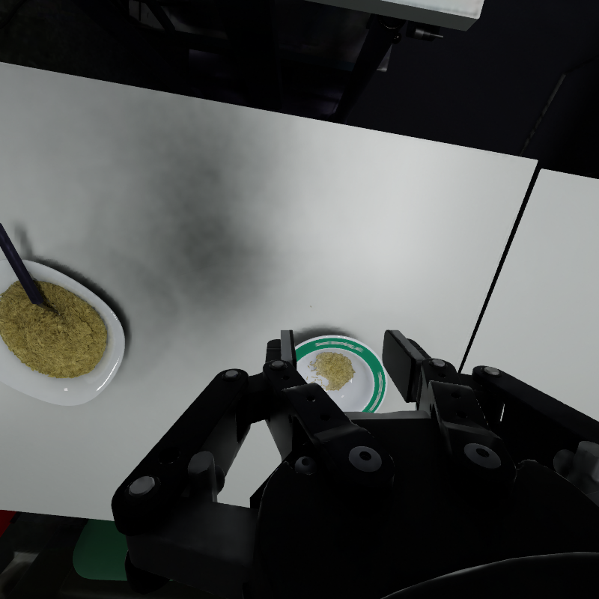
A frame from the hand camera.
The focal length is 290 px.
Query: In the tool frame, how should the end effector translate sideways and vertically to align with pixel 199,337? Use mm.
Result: 163 millimeters to the left, 112 millimeters down.
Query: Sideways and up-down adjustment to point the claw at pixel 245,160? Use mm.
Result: 78 millimeters to the left, 138 millimeters up.
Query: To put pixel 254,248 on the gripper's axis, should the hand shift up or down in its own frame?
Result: Up.
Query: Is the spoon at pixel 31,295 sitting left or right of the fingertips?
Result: Left.
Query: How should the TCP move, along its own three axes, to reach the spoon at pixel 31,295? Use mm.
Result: 369 millimeters to the left, 33 millimeters down, 237 millimeters forward.
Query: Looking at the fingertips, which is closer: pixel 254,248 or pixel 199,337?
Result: Pixel 254,248.
